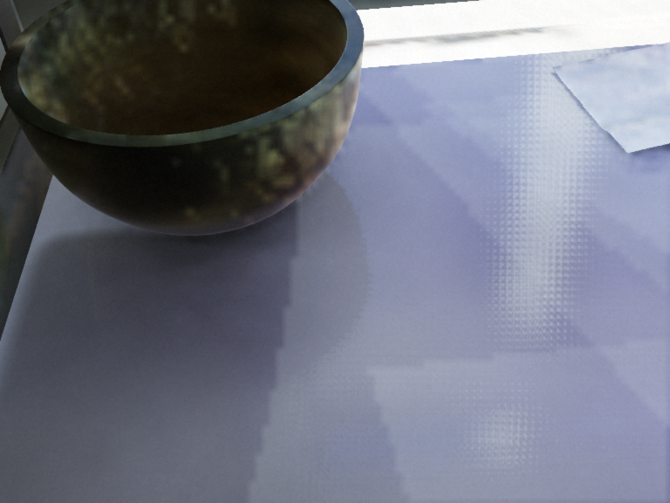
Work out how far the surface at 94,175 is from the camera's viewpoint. 584 mm.
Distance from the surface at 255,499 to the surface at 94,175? 271 mm.
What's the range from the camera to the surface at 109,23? 755 mm.
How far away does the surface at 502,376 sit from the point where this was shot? 571 mm.
